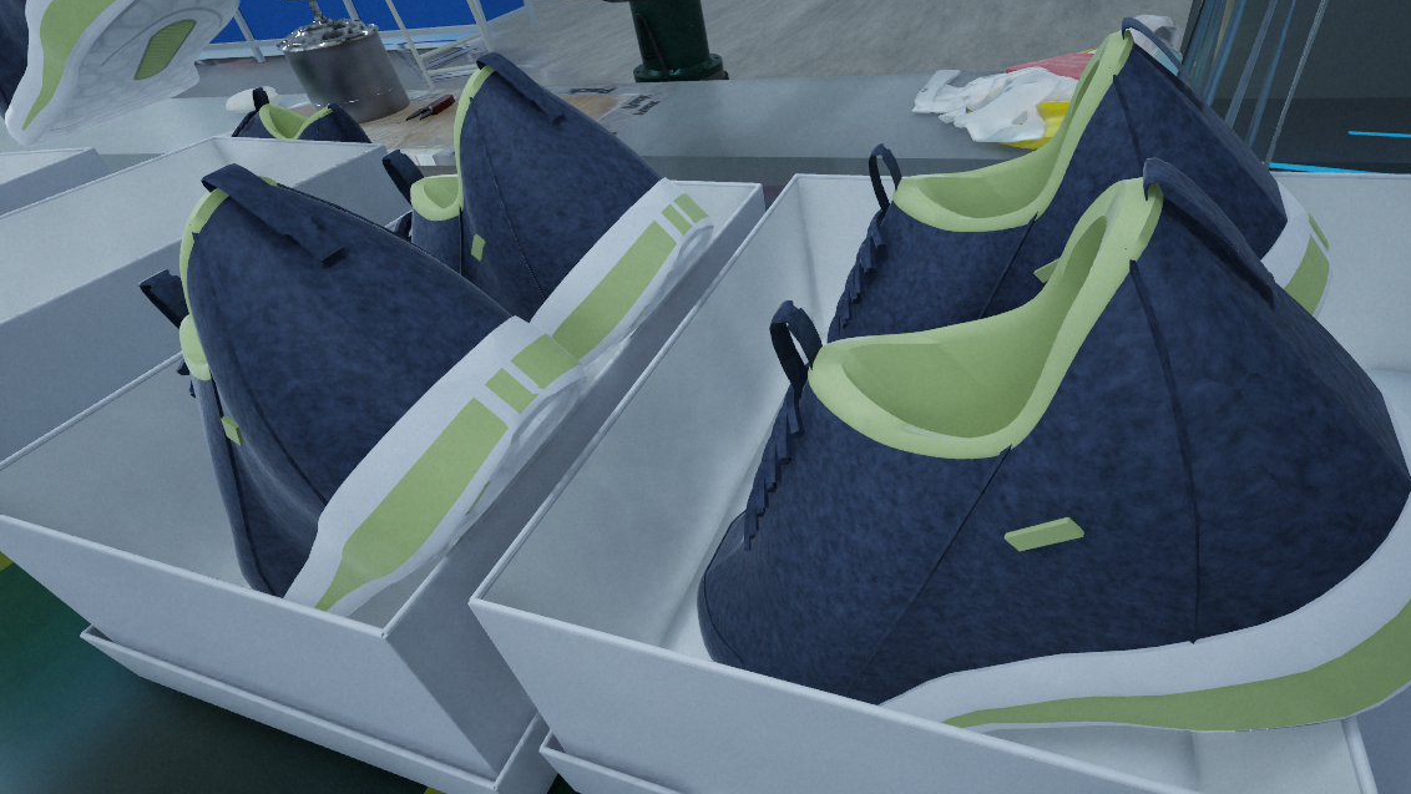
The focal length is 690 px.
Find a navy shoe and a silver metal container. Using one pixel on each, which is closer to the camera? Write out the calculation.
Navy shoe: pixel (363, 358), depth ≈ 19.5 cm
Silver metal container: pixel (350, 79), depth ≈ 94.3 cm
Compare the depths: 19.5 < 94.3
Closer: navy shoe
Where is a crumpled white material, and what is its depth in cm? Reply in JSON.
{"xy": [1002, 111], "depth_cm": 67.9}
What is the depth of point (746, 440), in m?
0.39
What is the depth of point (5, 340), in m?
0.38
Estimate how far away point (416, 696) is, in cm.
21.7
